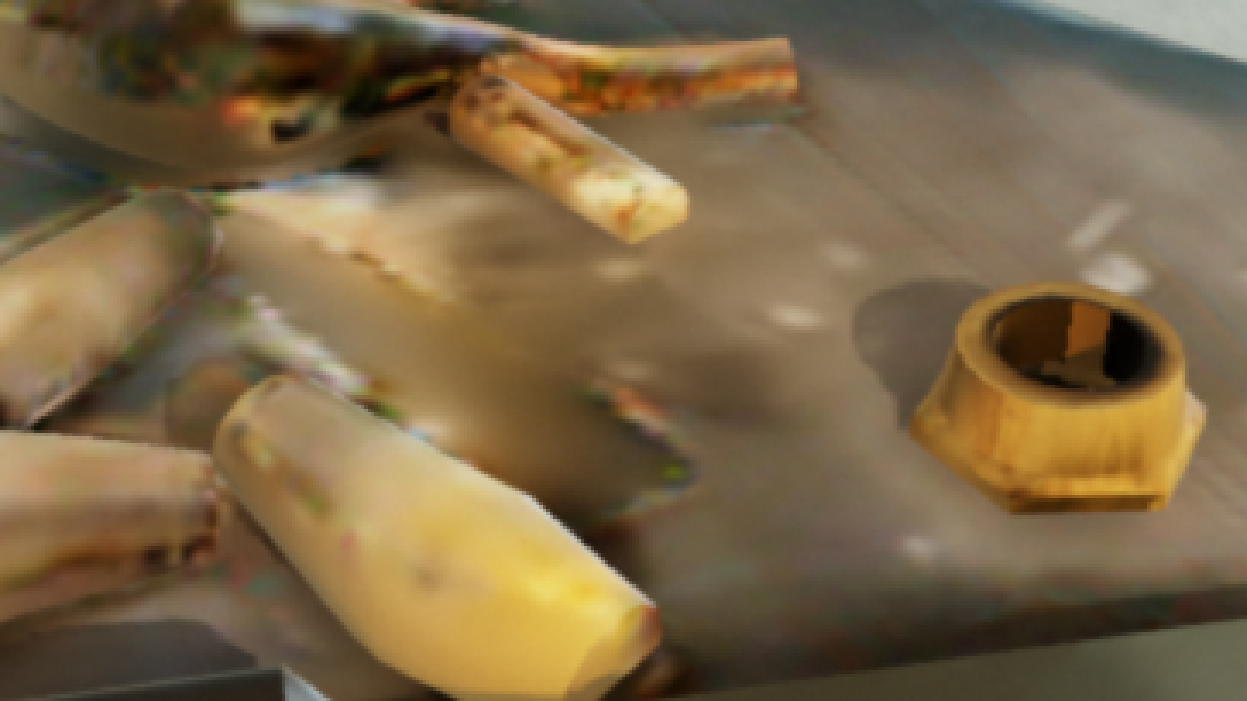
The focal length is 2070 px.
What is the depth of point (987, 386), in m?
0.186
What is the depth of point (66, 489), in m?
0.166
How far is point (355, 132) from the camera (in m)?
0.233
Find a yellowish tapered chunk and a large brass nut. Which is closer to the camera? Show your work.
Yellowish tapered chunk: at (465, 627), depth ≈ 15.8 cm
Large brass nut: at (1070, 324), depth ≈ 19.9 cm
Depths: 15.8 < 19.9
Answer: yellowish tapered chunk
